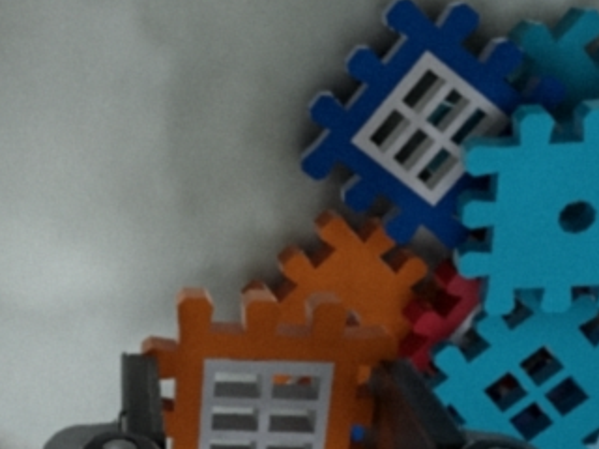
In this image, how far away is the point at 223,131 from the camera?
0.659 ft

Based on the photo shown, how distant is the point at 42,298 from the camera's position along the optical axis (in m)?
0.20

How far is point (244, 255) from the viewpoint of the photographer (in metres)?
0.21

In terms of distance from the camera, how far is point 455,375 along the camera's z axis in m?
0.22

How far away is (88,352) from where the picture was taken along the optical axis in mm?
211

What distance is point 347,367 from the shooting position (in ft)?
0.54

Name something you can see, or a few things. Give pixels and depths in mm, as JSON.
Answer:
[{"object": "teal block", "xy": [457, 373], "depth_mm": 218}, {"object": "blue block", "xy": [422, 202], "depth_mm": 206}]

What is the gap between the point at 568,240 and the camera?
8.05 inches

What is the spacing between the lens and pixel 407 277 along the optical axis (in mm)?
221
